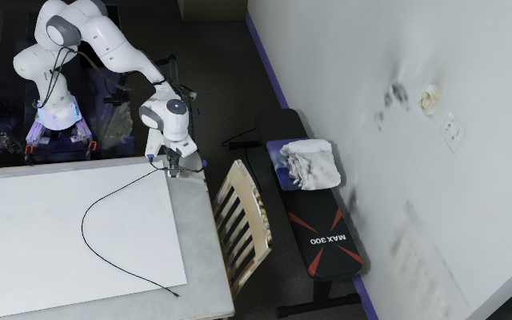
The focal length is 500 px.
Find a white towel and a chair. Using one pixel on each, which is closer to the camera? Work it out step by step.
White towel: at (318, 157), depth ≈ 258.0 cm
Chair: at (248, 202), depth ≈ 196.3 cm
Depths: 196.3 < 258.0
Answer: chair
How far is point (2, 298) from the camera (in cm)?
165.4
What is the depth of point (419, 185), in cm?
207.8
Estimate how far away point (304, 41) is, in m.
3.125
